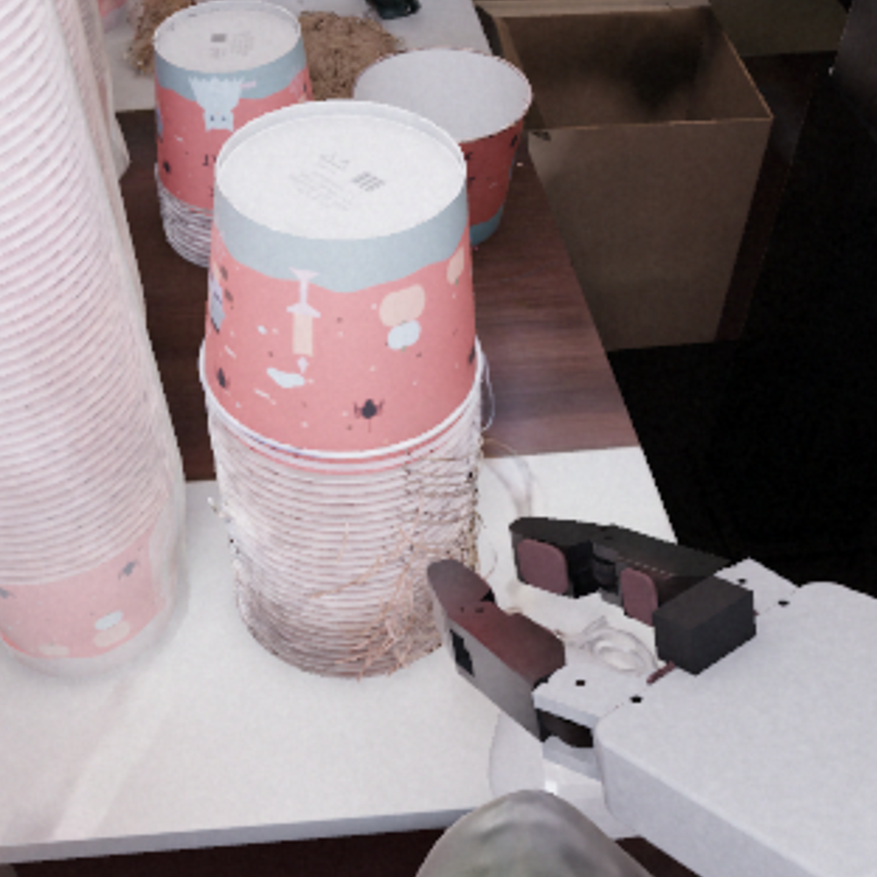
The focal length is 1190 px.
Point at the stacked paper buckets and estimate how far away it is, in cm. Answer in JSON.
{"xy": [324, 313], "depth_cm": 59.5}
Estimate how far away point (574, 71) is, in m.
1.613
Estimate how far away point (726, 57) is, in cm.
150.0
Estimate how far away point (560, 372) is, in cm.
101.3
